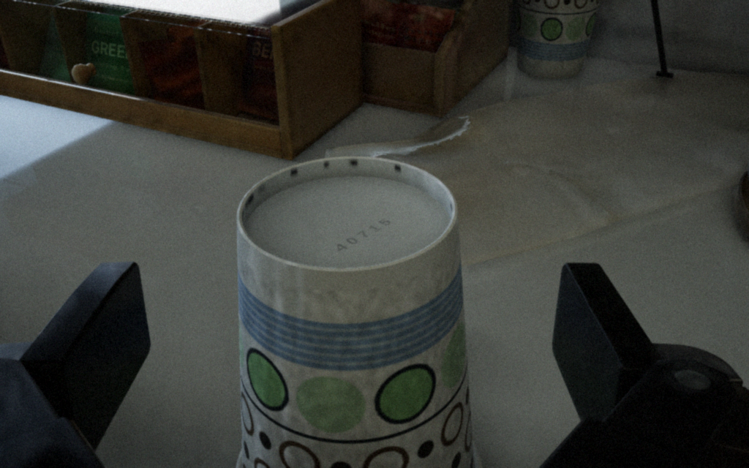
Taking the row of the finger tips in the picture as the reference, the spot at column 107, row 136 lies above it.
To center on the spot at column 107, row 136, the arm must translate left.
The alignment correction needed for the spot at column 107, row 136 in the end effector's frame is 20.1 centimeters to the left and 7.9 centimeters down.
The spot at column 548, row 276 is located 24.5 centimeters from the end effector's fingertips.
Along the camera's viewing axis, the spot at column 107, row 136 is 53.7 centimeters out.
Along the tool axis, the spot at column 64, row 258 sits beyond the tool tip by 22.1 centimeters.
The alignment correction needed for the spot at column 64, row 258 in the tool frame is 17.3 centimeters to the left and 10.5 centimeters down.
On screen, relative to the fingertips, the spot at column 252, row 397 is lower.
